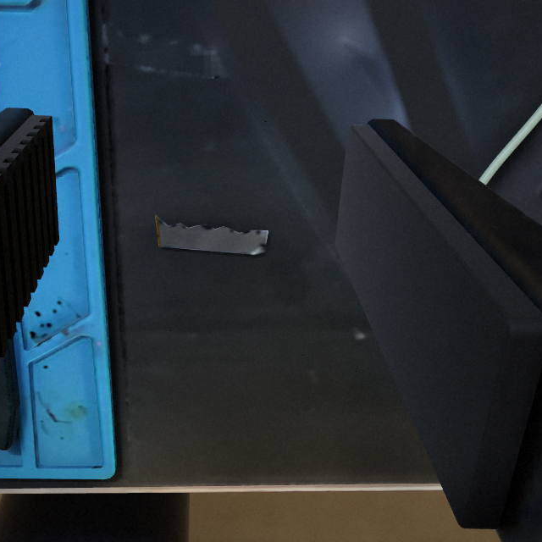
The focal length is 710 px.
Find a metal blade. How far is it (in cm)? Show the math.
Pixel: (177, 235)
Edges: (156, 230), (265, 245)
Span in the image = √((265 - 156)² + (245 - 230)²) = 110 px
Actual span ≈ 4.0 cm
Distance = focal length · actual span / span in the image = 710 · 4.0 / 110 = 25.8 cm
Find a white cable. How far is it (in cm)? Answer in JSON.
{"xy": [533, 118], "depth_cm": 23.7}
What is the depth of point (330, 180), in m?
0.25
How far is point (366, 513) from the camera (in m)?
1.29
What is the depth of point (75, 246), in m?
0.26
